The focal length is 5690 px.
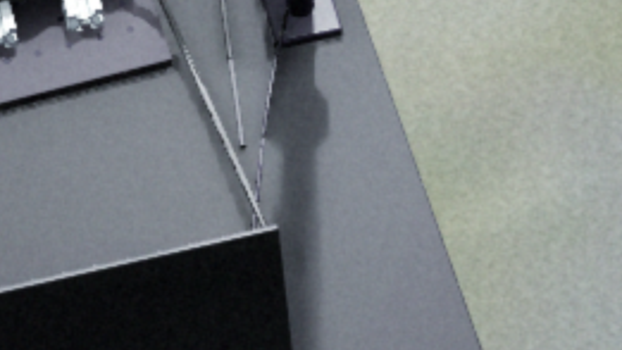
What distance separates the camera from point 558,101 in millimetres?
5390

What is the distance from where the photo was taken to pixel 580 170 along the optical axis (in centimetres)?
535.2

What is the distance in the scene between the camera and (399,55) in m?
5.418

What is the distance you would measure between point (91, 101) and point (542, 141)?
3.105 ft

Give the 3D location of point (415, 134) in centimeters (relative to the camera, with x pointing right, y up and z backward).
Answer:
(9.9, 3.8, -537.4)

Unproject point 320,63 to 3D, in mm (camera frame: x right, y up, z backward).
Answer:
(8, 89, -4523)

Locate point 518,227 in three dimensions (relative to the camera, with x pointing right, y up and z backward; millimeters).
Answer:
(194, -49, -5322)

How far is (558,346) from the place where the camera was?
525.8cm

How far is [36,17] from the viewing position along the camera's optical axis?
4.531 meters

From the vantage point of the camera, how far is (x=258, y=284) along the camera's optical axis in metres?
4.209

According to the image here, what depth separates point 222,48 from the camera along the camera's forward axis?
4.530 m

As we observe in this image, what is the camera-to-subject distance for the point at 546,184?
5.345 m

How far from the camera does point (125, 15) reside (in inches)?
178.39
